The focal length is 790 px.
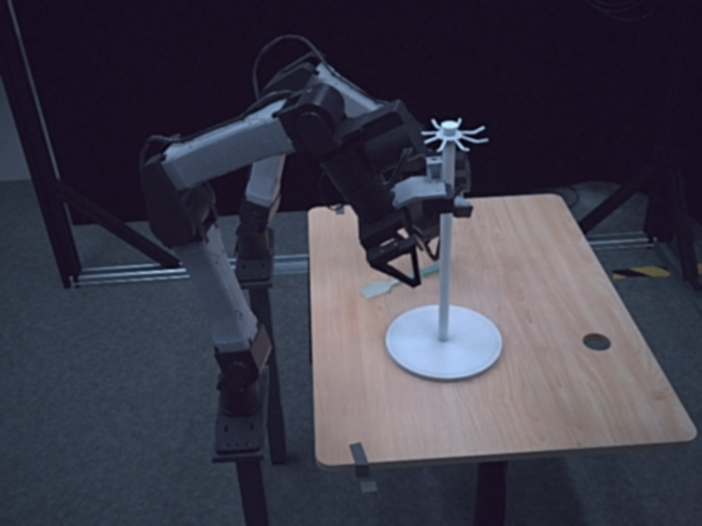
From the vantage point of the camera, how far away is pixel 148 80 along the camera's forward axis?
277.7 centimetres

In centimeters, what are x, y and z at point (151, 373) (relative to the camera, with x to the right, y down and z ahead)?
(-58.5, 32.5, 232.3)

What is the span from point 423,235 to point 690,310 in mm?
1344

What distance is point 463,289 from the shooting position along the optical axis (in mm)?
1574

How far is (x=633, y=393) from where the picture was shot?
1315 millimetres

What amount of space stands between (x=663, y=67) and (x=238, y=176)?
1.546 metres

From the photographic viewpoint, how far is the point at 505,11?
2.699 m

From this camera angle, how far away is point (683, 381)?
2.202m

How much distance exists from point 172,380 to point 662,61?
1910 mm

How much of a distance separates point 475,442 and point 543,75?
188.7cm

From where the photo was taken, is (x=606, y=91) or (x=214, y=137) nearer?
(x=214, y=137)

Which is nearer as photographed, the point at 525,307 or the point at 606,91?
the point at 525,307

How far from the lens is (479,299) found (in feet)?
5.075

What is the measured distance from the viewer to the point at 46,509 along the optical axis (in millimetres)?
1925

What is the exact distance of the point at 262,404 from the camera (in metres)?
1.299

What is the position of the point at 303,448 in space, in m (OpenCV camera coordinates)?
(-0.124, 0.481, 2.053)

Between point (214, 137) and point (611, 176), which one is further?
point (611, 176)
